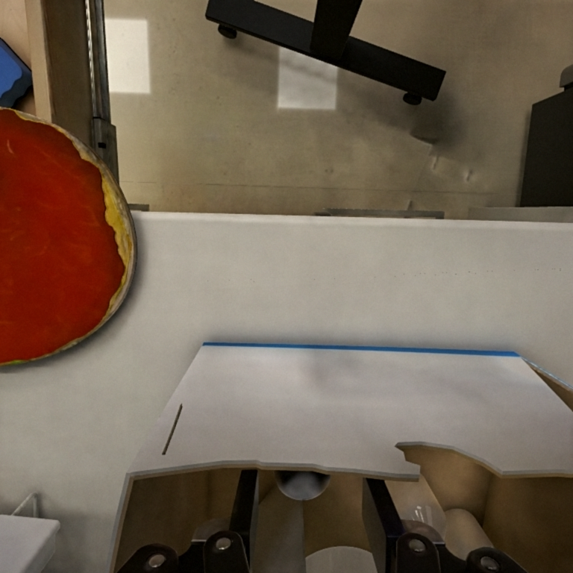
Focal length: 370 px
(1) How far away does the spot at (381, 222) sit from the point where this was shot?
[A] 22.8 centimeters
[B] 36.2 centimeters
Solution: [A]
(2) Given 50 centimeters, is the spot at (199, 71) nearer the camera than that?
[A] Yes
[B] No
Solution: [B]
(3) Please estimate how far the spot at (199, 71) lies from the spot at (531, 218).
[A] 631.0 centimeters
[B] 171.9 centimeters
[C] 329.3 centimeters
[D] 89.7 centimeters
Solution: [D]
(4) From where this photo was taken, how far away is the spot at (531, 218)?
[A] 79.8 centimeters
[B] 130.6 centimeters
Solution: [A]
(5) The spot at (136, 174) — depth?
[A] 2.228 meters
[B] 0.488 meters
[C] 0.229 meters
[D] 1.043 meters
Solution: [D]
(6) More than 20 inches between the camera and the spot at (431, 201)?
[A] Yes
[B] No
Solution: [A]
